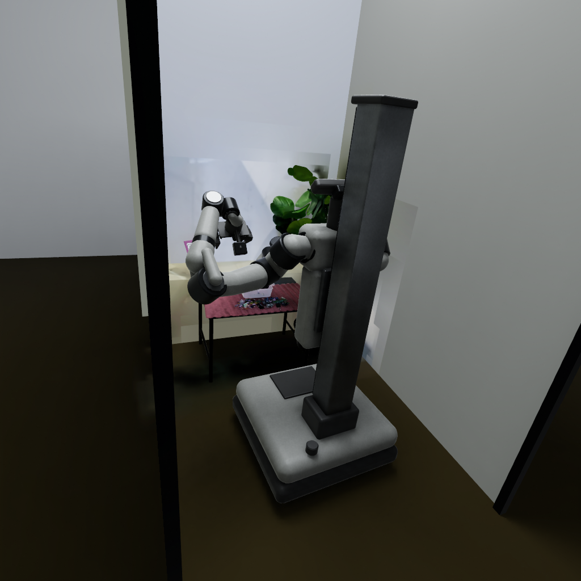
The image puts point <334, 415> at a depth of 124 cm.
The image puts point <323, 416> at a depth of 122 cm.
The image puts point <140, 105> at a depth of 42 cm.
The image puts point <277, 373> at a depth of 153 cm.
The image puts point <141, 129> at a depth of 43 cm.
The image puts point <310, 426> at a depth of 128 cm.
